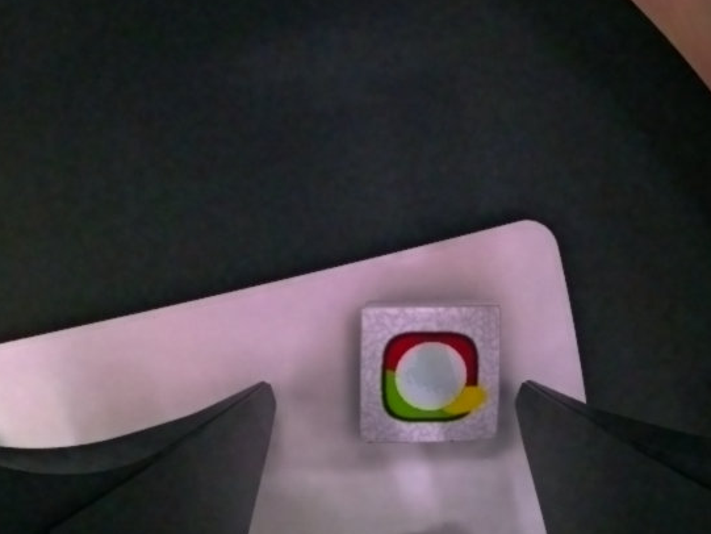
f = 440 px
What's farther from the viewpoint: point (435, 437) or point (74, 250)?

point (74, 250)

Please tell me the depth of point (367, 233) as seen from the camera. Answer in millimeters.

141

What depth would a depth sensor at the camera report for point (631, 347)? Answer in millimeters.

135

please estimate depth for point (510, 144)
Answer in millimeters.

138

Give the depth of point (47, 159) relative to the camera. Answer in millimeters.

150

